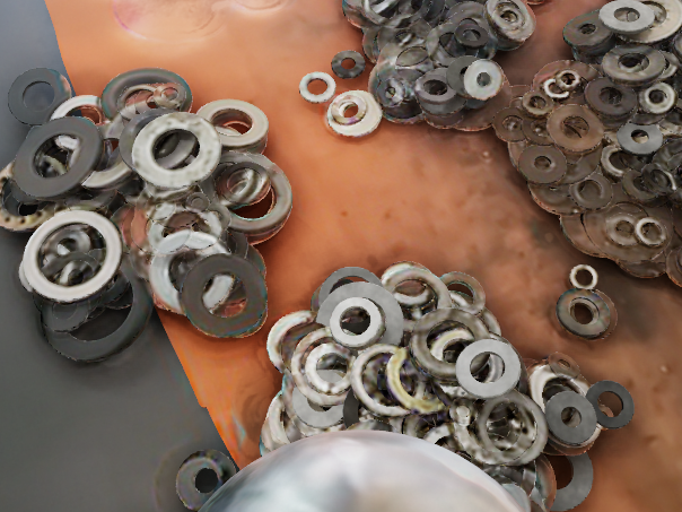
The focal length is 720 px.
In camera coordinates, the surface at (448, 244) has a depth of 20.7 cm.
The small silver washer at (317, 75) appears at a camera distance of 22.9 cm.
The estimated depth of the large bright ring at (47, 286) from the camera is 19.7 cm.
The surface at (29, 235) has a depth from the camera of 21.4 cm.
